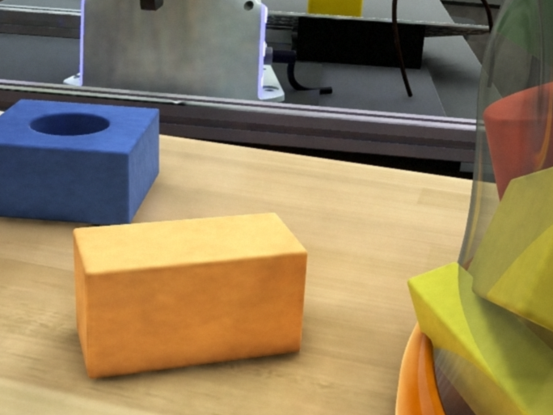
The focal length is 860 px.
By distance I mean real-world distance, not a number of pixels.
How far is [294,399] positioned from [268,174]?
214 millimetres

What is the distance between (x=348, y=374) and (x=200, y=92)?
0.40 meters

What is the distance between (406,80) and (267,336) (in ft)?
1.61

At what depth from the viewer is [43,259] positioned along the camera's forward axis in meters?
0.37

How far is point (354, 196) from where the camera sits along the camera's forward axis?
45.5 centimetres

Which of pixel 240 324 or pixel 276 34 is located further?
pixel 276 34

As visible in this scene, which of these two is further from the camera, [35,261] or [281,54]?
[281,54]

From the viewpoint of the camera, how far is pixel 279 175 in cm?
47.9

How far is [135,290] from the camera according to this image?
0.912 ft

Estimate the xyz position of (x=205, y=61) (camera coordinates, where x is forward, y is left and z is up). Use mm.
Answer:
(656, 54, 111)

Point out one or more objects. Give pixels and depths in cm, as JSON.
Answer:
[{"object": "blue block", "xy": [80, 160], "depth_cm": 39.0}, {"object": "orange block", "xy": [237, 302], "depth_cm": 29.2}]

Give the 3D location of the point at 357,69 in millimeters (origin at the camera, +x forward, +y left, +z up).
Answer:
(848, -80, 135)

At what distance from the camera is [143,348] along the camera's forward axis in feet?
0.94

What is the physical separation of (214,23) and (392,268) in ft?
1.10

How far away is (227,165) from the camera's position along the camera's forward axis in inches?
19.28

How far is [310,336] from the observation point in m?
0.32

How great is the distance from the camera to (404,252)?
1.289 feet

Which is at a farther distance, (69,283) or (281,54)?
(281,54)
